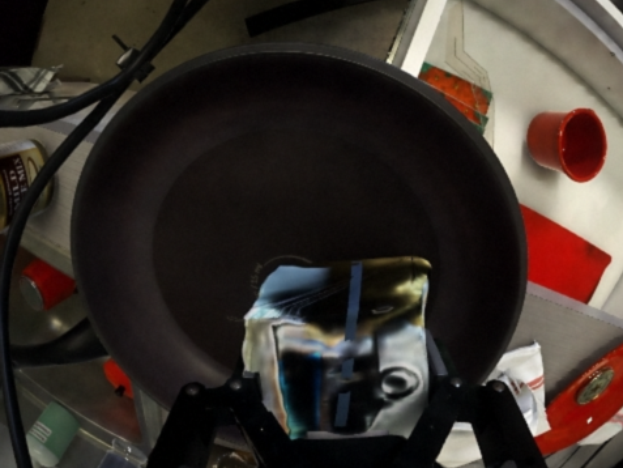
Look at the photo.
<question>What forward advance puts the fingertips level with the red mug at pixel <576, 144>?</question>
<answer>Close to 20.7 centimetres.</answer>
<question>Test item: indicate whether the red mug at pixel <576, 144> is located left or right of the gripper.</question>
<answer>Right, no doubt.</answer>
